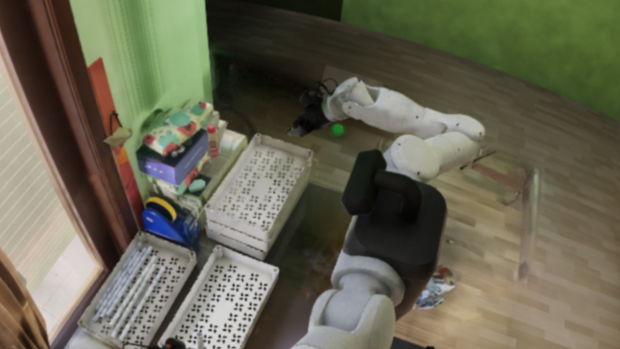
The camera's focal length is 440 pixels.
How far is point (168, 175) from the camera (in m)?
1.21
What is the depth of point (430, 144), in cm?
92.5
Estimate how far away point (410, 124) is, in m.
1.10
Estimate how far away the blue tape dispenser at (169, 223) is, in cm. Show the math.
Physical size ≈ 18.3 cm
Edge pixels: (142, 213), (197, 233)
Apparent size = √((197 - 142)² + (233 - 213)²) = 59 px
Depth = focal length · physical size / apparent size = 440 · 18.3 / 59 = 136.5 cm
